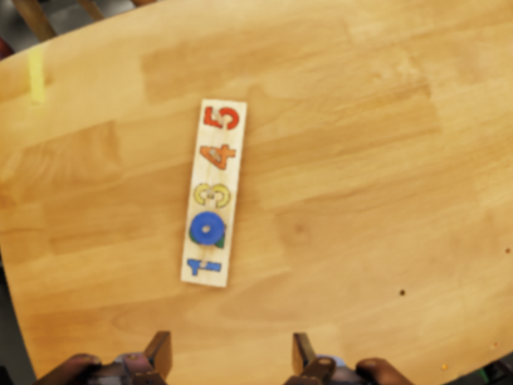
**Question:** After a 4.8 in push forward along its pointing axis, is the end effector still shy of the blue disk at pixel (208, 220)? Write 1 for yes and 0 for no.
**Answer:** 1

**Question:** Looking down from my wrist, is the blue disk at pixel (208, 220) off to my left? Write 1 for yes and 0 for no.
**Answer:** 1

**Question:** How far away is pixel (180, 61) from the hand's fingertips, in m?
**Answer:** Around 0.362 m, I'd say.

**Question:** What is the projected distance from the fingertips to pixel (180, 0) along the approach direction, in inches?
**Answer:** Estimated 10.1 in.

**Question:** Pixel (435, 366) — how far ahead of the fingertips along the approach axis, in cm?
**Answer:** 22.5 cm from the fingertips.

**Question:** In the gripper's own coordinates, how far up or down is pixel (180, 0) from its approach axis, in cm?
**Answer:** Move 33.3 cm up.

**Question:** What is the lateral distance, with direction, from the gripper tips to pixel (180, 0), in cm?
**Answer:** It comes to 8.2 cm to the left.

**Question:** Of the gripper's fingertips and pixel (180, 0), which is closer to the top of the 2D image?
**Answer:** Pixel (180, 0) is nearer the top of the 2D image than the gripper's fingertips.

